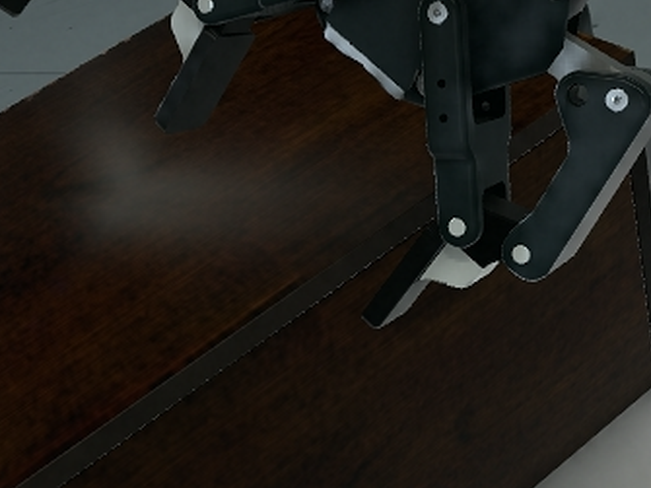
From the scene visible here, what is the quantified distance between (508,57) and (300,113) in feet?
0.718

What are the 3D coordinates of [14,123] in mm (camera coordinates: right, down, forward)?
(-164, -63, 551)

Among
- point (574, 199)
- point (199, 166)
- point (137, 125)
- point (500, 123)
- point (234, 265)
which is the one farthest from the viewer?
point (137, 125)

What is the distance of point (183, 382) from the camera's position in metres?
0.377

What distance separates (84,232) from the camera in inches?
17.98

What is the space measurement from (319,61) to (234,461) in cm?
20.3

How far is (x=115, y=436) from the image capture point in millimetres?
370

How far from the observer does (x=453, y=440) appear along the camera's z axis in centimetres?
48.3

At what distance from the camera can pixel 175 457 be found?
1.280 feet

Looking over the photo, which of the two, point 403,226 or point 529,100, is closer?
point 403,226

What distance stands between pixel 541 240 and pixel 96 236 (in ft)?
0.781

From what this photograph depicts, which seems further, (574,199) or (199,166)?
(199,166)

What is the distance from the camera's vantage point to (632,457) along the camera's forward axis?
21.14 inches

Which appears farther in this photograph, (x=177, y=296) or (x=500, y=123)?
(x=177, y=296)

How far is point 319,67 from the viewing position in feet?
1.655

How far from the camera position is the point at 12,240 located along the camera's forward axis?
468 millimetres

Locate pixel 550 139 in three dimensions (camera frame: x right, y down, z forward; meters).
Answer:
(0.094, -0.044, 0.434)

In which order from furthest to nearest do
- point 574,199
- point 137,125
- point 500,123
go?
point 137,125
point 500,123
point 574,199

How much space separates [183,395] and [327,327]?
0.063 m

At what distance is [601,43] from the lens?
1.480 ft

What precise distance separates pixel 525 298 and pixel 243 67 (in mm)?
182

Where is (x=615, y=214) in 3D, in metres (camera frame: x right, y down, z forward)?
(0.133, -0.013, 0.481)

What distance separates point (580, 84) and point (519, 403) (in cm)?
26.9
